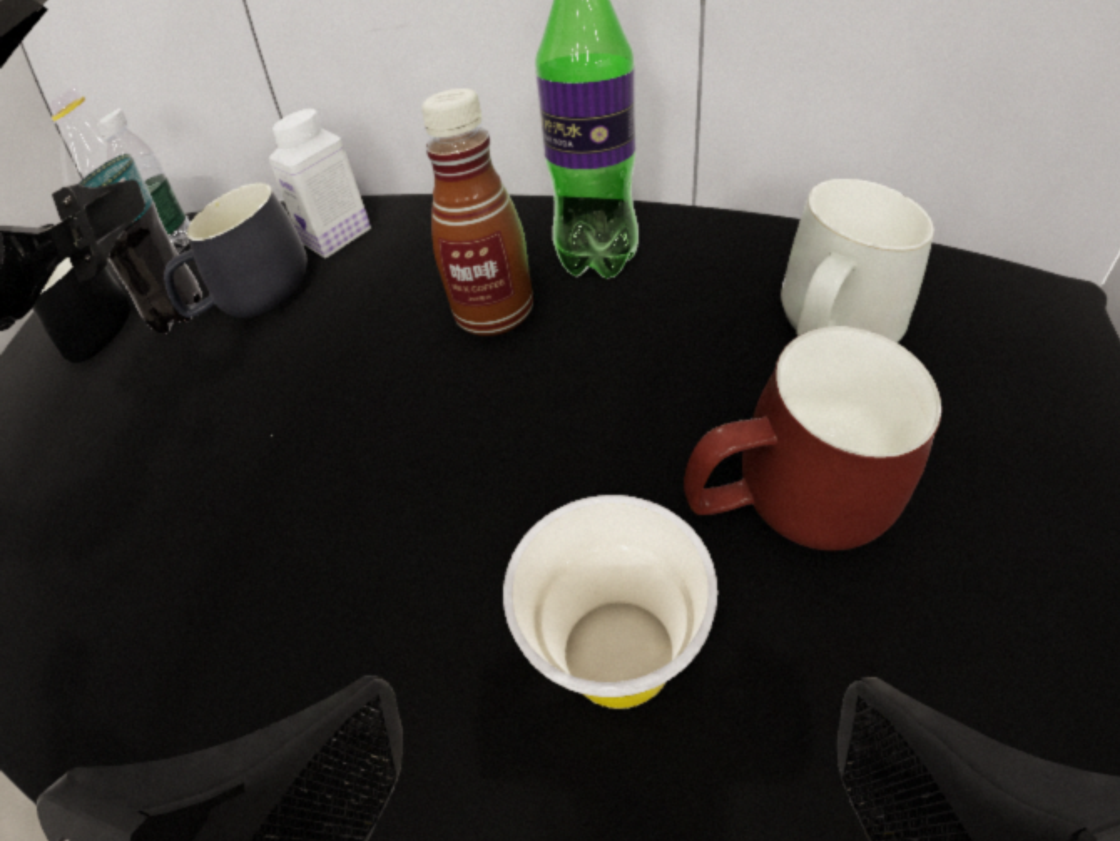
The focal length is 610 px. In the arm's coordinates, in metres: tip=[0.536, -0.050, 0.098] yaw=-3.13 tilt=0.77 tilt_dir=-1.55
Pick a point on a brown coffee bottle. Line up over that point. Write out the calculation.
Brown coffee bottle: pixel (462, 226)
Going straight down, the gripper lands at: (636, 783)
Offset right in the picture ≈ -0.101 m
Offset up in the picture ≈ 0.277 m
Picture right, in the arm's axes = (cos(yaw), sin(yaw)) = (cos(-3.13), sin(-3.13)) = (-1.000, -0.012)
Picture up, in the arm's axes = (-sin(yaw), cos(yaw)) = (0.012, -1.000)
Move = offset right · picture right + offset up · picture up = -0.101 · (-1.000, -0.012) + 0.277 · (0.012, -1.000) = (0.104, -0.276) m
New position = tip + move = (0.536, -0.050) + (0.104, -0.276) = (0.640, -0.326) m
Length of the move = √(0.104² + (-0.276)²) = 0.295 m
Lined up to begin with (within 0.02 m)? 0.295 ≥ 0.02, so no
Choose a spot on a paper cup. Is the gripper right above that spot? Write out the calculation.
Paper cup: pixel (600, 581)
Going straight down, the gripper lands at: (636, 783)
Offset right in the picture ≈ -0.015 m
Offset up in the picture ≈ 0.086 m
Picture right, in the arm's axes = (cos(yaw), sin(yaw)) = (cos(-3.13), sin(-3.13)) = (-1.000, -0.012)
Picture up, in the arm's axes = (-sin(yaw), cos(yaw)) = (0.012, -1.000)
Move = offset right · picture right + offset up · picture up = -0.015 · (-1.000, -0.012) + 0.086 · (0.012, -1.000) = (0.016, -0.086) m
New position = tip + move = (0.536, -0.050) + (0.016, -0.086) = (0.552, -0.136) m
Length of the move = √(0.016² + (-0.086)²) = 0.087 m
Lined up (within 0.02 m)? 0.087 ≥ 0.02, so no
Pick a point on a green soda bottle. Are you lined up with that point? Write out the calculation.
Green soda bottle: pixel (594, 121)
Going straight down, the gripper lands at: (636, 783)
Offset right in the picture ≈ -0.024 m
Offset up in the picture ≈ 0.333 m
Picture right, in the arm's axes = (cos(yaw), sin(yaw)) = (cos(-3.13), sin(-3.13)) = (-1.000, -0.012)
Picture up, in the arm's axes = (-sin(yaw), cos(yaw)) = (0.012, -1.000)
Move = offset right · picture right + offset up · picture up = -0.024 · (-1.000, -0.012) + 0.333 · (0.012, -1.000) = (0.028, -0.333) m
New position = tip + move = (0.536, -0.050) + (0.028, -0.333) = (0.564, -0.383) m
Length of the move = √(0.028² + (-0.333)²) = 0.334 m
Lined up (within 0.02 m)? 0.334 ≥ 0.02, so no
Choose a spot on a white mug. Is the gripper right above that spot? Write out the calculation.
White mug: pixel (851, 263)
Going straight down, the gripper lands at: (636, 783)
Offset right in the picture ≈ 0.127 m
Offset up in the picture ≈ 0.261 m
Picture right, in the arm's axes = (cos(yaw), sin(yaw)) = (cos(-3.13), sin(-3.13)) = (-1.000, -0.012)
Picture up, in the arm's axes = (-sin(yaw), cos(yaw)) = (0.012, -1.000)
Move = offset right · picture right + offset up · picture up = 0.127 · (-1.000, -0.012) + 0.261 · (0.012, -1.000) = (-0.124, -0.263) m
New position = tip + move = (0.536, -0.050) + (-0.124, -0.263) = (0.412, -0.313) m
Length of the move = √((-0.124)² + (-0.263)²) = 0.291 m
Lined up (within 0.02 m)? 0.291 ≥ 0.02, so no
